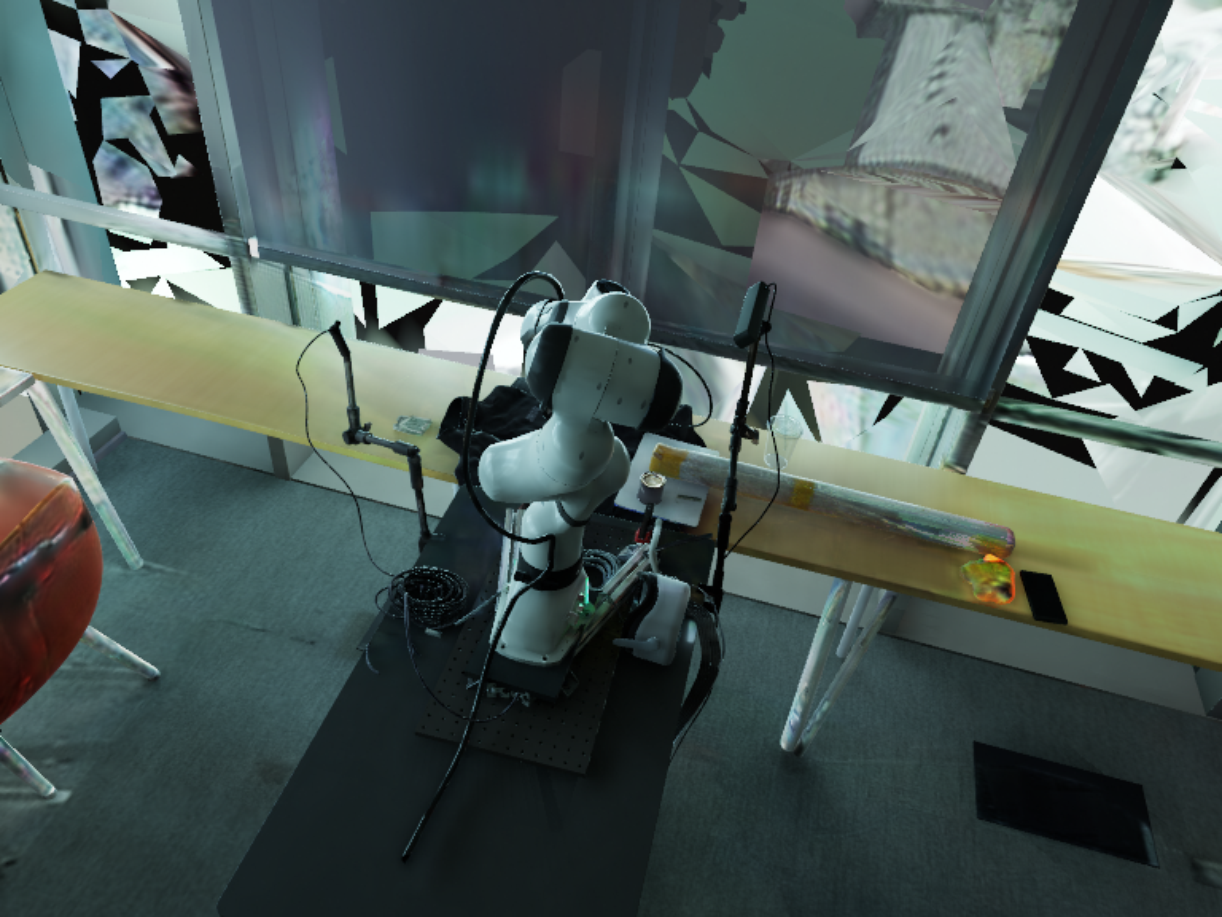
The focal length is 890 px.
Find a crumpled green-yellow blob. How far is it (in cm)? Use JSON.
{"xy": [998, 575], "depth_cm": 197.2}
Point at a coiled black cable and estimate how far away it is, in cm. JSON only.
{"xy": [457, 612], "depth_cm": 172.8}
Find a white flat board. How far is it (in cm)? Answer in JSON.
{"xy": [672, 511], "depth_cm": 205.2}
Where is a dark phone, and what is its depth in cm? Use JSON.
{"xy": [1038, 597], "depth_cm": 195.3}
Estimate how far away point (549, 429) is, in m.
1.239
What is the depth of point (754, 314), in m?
1.663
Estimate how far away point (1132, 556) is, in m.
2.100
